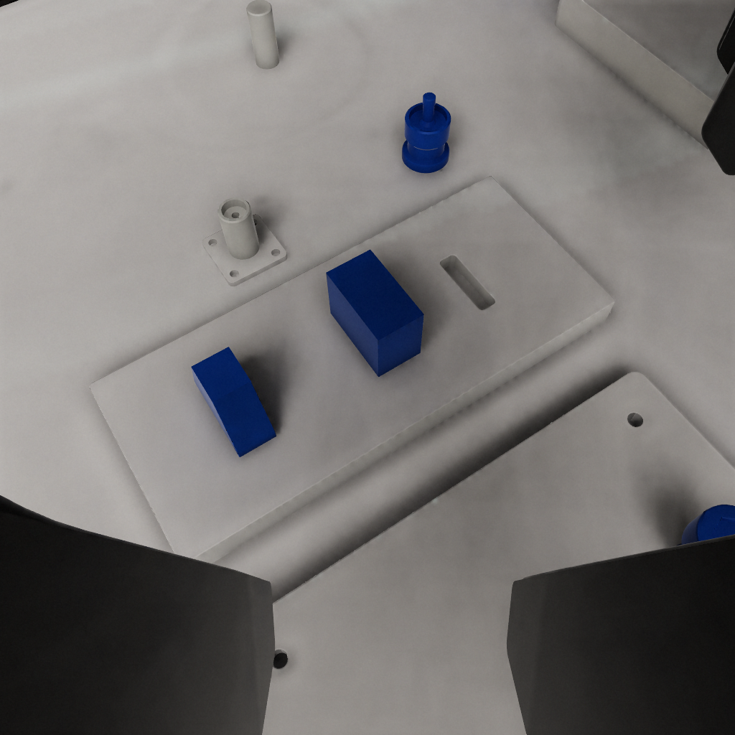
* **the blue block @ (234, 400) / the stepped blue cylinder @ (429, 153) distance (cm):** 9.7
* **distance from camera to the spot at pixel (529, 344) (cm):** 16.6
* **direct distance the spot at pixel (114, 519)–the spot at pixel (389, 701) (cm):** 7.1
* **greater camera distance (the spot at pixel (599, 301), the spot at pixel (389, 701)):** spot at pixel (599, 301)
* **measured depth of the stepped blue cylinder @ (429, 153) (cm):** 19.9
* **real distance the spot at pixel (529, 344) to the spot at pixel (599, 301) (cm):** 2.2
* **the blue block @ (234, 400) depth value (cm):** 14.4
